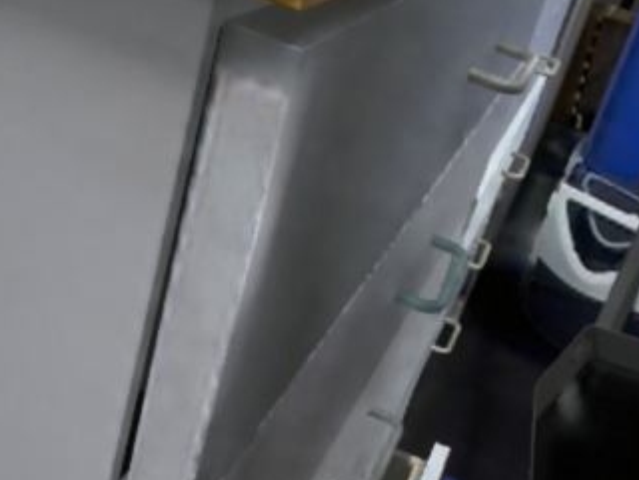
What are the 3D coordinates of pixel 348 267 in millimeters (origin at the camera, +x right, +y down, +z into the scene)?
(11, 10, 381)

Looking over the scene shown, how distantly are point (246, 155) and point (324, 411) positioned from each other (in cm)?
26.8

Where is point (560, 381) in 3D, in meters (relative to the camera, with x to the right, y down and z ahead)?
(0.038, 0.022, 0.156)

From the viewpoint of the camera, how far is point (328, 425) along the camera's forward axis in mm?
515

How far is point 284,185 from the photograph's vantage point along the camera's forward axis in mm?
243

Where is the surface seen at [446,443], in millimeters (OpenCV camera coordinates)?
(202, 323, 1588)

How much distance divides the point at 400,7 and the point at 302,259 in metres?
0.079

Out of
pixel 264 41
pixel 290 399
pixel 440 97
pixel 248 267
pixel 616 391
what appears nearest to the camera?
pixel 616 391

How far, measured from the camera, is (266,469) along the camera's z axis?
37.3 centimetres

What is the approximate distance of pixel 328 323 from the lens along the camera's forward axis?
0.383 m

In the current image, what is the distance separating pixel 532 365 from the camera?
1900 mm

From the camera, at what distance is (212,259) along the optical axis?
240 millimetres

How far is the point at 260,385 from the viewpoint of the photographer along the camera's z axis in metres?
0.301

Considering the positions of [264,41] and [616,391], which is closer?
[616,391]

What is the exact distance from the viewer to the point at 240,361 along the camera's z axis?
0.265 metres

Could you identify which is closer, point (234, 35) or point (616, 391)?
point (616, 391)

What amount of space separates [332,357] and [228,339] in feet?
0.617

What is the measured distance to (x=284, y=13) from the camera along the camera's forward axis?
24.1 cm

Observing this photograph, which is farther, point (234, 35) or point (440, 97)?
point (440, 97)

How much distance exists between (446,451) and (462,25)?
29.52 inches

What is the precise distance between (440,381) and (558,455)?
5.331 feet

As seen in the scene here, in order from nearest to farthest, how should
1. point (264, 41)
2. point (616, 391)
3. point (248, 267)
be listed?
point (616, 391)
point (264, 41)
point (248, 267)

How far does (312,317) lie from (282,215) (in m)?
0.099
